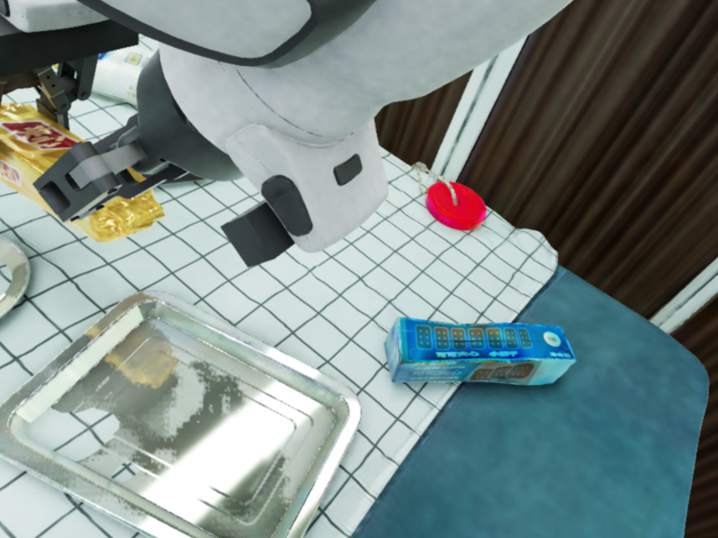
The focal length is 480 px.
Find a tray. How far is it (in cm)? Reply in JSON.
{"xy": [144, 357], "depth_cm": 43.0}
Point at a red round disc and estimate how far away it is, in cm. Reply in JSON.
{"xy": [457, 201], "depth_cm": 69.5}
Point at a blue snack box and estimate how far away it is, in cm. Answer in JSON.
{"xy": [431, 345], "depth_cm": 48.0}
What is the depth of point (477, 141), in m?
0.718
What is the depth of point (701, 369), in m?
0.652
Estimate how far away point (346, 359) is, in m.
0.495
